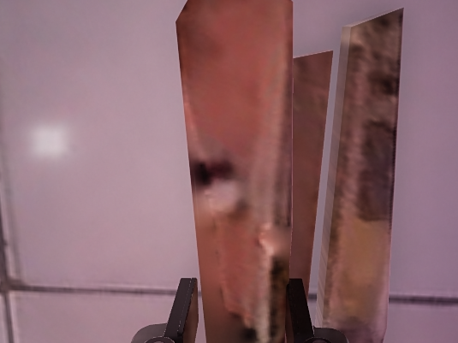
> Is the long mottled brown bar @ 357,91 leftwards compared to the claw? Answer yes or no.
No.
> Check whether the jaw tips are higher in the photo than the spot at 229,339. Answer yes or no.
Yes.
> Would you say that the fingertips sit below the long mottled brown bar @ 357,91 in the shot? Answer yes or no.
Yes.
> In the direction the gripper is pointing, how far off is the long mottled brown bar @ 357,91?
~0.021 m.
